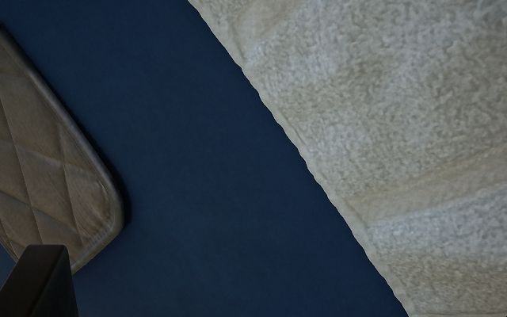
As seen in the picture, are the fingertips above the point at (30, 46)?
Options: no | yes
no
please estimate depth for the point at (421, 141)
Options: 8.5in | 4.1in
8.5in
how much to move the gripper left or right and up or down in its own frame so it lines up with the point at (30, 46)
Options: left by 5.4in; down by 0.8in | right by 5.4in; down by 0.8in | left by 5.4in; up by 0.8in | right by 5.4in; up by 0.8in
left by 5.4in; down by 0.8in
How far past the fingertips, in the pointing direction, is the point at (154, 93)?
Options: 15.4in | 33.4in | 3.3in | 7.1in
7.1in
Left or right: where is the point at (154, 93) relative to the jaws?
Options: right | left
left
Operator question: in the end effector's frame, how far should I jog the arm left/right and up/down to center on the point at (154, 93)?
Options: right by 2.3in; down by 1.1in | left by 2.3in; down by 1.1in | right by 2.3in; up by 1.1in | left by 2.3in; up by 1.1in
left by 2.3in; down by 1.1in
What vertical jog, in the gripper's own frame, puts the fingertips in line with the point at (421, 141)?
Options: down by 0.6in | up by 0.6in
down by 0.6in
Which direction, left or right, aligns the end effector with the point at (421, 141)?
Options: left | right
right
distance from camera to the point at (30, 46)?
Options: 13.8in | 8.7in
13.8in
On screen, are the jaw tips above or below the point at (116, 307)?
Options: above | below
above
